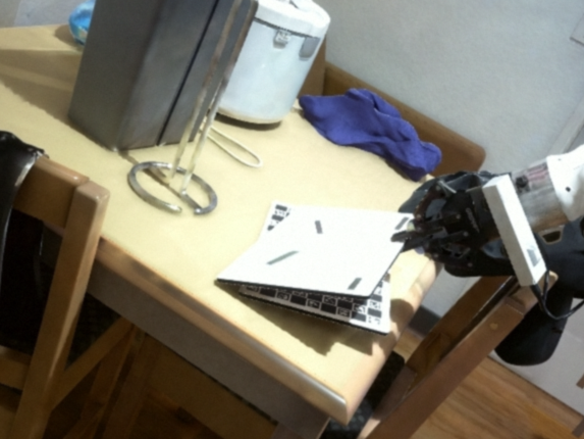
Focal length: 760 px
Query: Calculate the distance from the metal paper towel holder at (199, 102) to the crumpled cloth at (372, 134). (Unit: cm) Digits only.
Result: 63
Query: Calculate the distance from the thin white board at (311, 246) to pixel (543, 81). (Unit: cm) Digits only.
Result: 148
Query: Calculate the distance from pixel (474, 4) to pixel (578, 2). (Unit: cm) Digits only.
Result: 30
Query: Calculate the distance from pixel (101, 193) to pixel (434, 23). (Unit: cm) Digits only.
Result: 173
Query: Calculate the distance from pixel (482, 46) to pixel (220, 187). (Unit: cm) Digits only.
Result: 138
